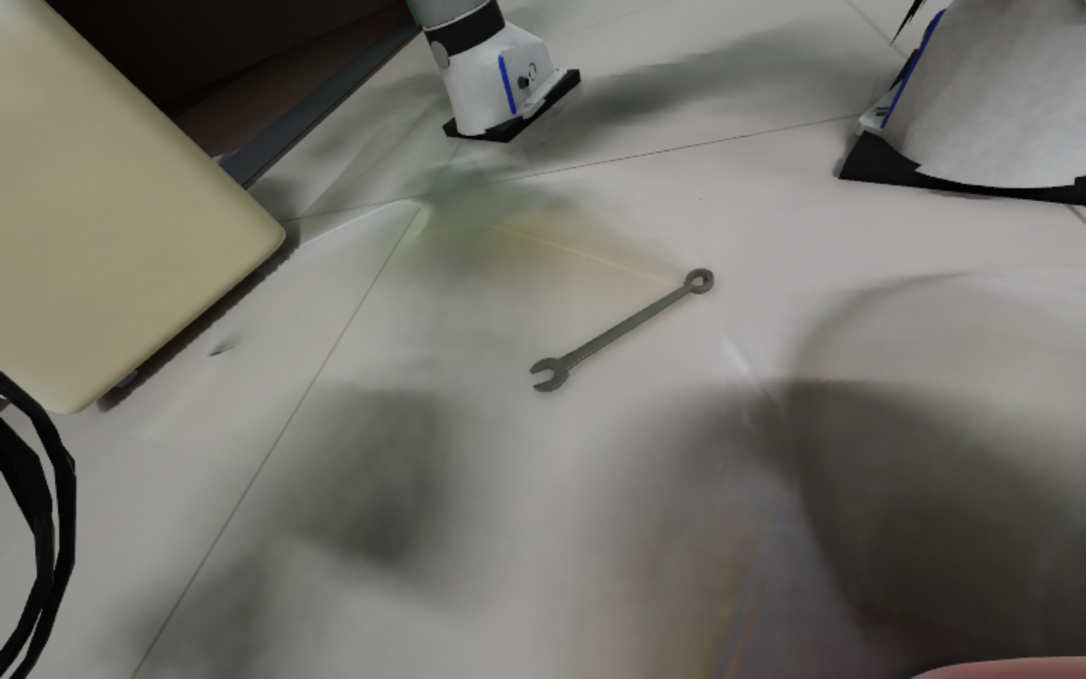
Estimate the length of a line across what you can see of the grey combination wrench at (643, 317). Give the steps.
Real size ≈ 14.7 cm
Opposite edges: (554, 371), (713, 277)
Size in pixels = √((713 − 554)² + (371 − 277)²) = 185 px
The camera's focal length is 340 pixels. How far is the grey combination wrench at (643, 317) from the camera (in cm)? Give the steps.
Depth = focal length × real size / size in pixels = 340 × 14.7 / 185 = 27.0 cm
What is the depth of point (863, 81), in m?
0.379
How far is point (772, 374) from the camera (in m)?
0.226
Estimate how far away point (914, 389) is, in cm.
19.8
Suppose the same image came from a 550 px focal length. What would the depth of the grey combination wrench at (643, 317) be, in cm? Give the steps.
Depth = focal length × real size / size in pixels = 550 × 14.7 / 185 = 43.7 cm
